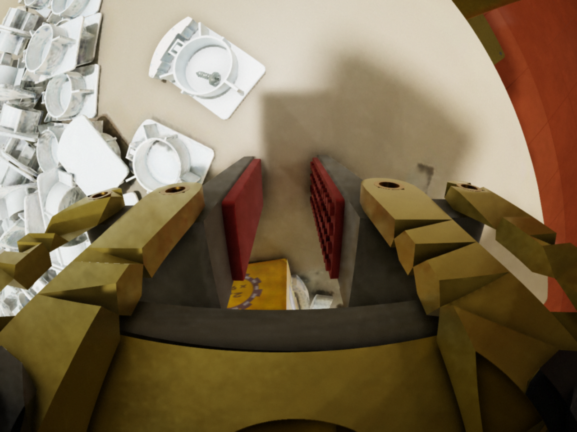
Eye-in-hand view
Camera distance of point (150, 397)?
Estimated at 0.013 meters.
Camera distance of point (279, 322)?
Estimated at 0.021 meters.
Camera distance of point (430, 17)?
Estimated at 0.080 meters.
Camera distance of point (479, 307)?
Estimated at 0.016 meters.
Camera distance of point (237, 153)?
Estimated at 0.109 meters.
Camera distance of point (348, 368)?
Estimated at 0.016 meters.
